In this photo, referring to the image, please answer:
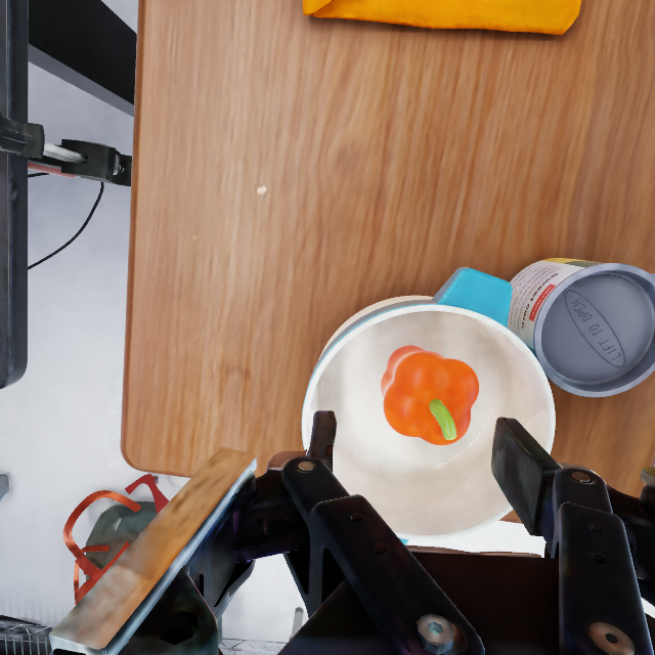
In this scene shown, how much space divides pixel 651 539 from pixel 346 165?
0.707ft

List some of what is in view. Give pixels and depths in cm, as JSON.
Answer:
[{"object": "orange-red toy pepper", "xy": [418, 381], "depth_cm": 21.8}]

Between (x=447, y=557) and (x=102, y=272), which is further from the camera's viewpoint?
(x=102, y=272)

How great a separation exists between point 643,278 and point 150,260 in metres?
0.261

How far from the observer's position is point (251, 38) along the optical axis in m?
0.242

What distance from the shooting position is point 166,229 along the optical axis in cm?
26.5

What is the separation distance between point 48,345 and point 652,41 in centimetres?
119.2

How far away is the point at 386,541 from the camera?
8.4 cm

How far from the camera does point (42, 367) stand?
107.5cm

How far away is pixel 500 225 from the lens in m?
0.258

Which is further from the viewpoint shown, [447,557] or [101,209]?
[101,209]

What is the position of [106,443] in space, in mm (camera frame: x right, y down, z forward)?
(-550, 290, 1114)

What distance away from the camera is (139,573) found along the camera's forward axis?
0.074 metres

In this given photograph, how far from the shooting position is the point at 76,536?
1.171 meters

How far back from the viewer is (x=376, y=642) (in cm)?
7.0

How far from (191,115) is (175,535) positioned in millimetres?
235

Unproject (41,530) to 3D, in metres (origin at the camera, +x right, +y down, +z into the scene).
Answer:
(-0.748, 0.532, 1.169)

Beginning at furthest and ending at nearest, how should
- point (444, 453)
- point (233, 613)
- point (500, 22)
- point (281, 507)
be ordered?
point (233, 613) → point (444, 453) → point (500, 22) → point (281, 507)
